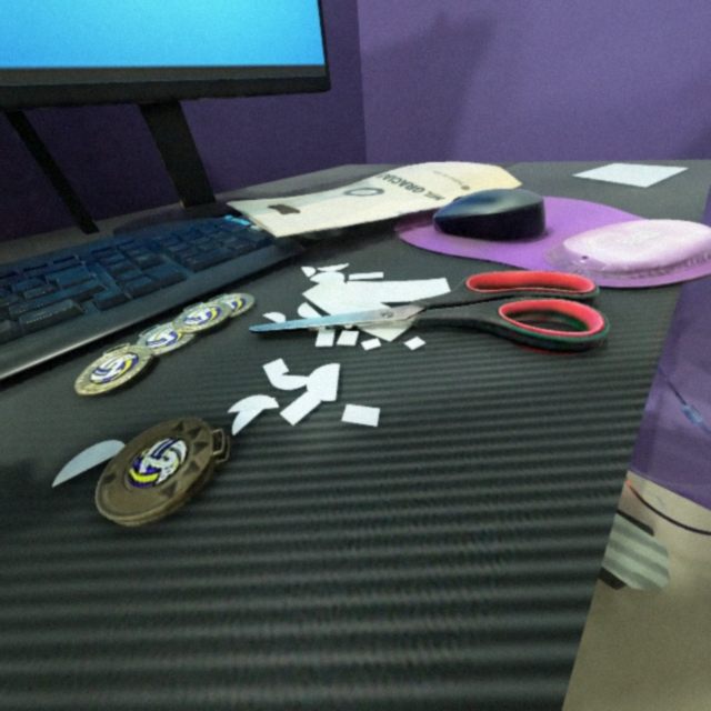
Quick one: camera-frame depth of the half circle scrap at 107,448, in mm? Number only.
107

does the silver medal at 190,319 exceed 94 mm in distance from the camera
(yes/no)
yes

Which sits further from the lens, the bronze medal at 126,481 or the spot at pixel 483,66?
spot at pixel 483,66

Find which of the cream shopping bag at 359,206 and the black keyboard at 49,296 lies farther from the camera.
cream shopping bag

